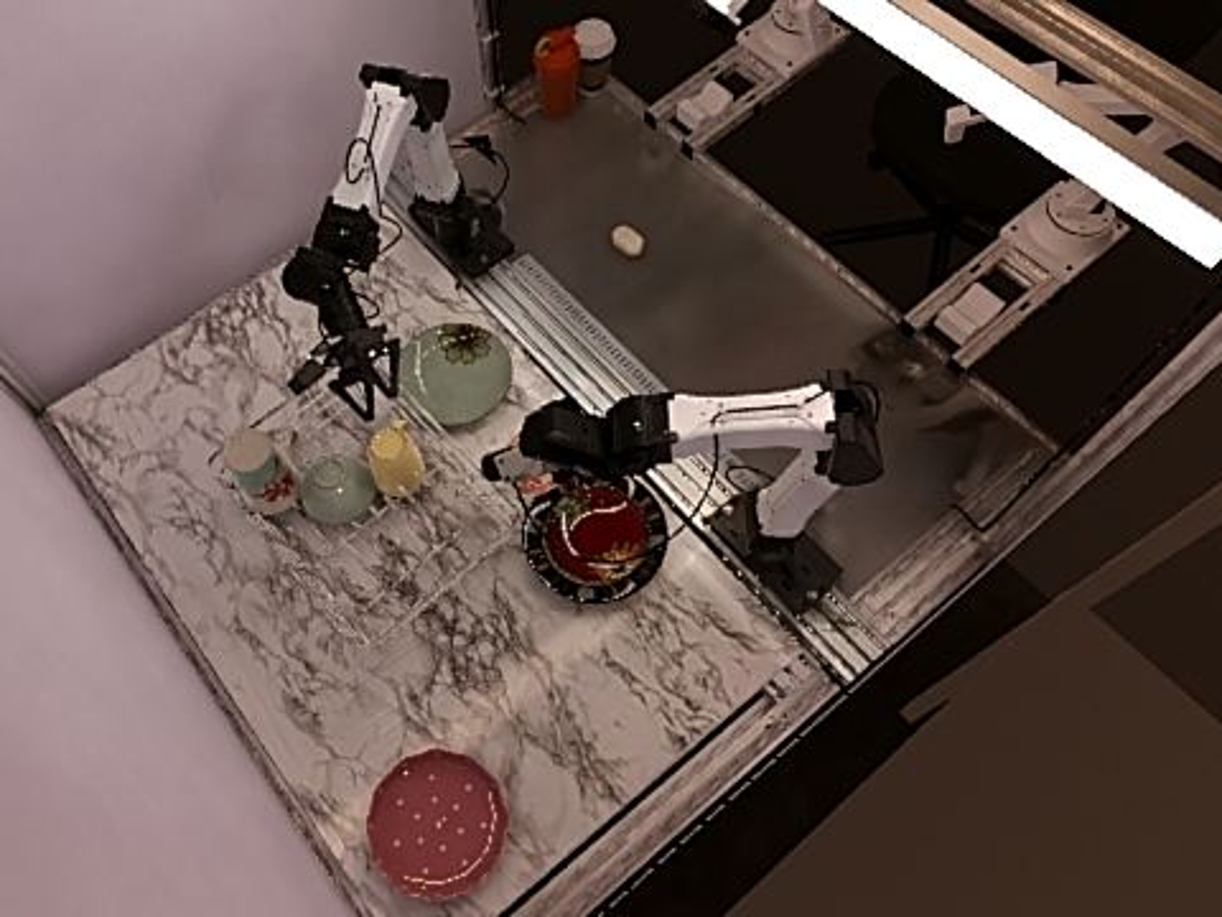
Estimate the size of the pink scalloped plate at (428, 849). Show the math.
Real span ~ 19.5 cm
Opposite edges: (384, 877), (489, 771)
Apparent span = sqrt((489 - 384)**2 + (877 - 771)**2) = 149 px
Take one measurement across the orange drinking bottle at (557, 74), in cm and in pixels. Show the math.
Real span ~ 16.7 cm
Opposite edges: (557, 30), (557, 116)
Apparent span = 116 - 30 = 86 px
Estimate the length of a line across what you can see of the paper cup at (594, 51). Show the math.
Real span ~ 13.7 cm
Opposite edges: (594, 20), (594, 96)
Apparent span = 96 - 20 = 76 px
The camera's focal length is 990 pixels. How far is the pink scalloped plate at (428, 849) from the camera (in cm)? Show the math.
Distance = focal length * real span / apparent span = 990 * 19.5 / 149 = 129.6 cm
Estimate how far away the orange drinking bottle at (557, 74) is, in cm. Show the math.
Distance = focal length * real span / apparent span = 990 * 16.7 / 86 = 192.2 cm
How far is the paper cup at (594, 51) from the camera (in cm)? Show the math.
Distance = focal length * real span / apparent span = 990 * 13.7 / 76 = 178.5 cm
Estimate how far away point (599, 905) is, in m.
1.398
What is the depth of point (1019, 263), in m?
1.677
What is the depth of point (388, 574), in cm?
154.1
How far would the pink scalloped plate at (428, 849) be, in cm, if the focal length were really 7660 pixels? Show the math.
Distance = focal length * real span / apparent span = 7660 * 19.5 / 149 = 1002.5 cm
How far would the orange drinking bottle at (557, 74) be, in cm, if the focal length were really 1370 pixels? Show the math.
Distance = focal length * real span / apparent span = 1370 * 16.7 / 86 = 266.0 cm
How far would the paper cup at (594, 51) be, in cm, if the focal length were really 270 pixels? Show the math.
Distance = focal length * real span / apparent span = 270 * 13.7 / 76 = 48.7 cm
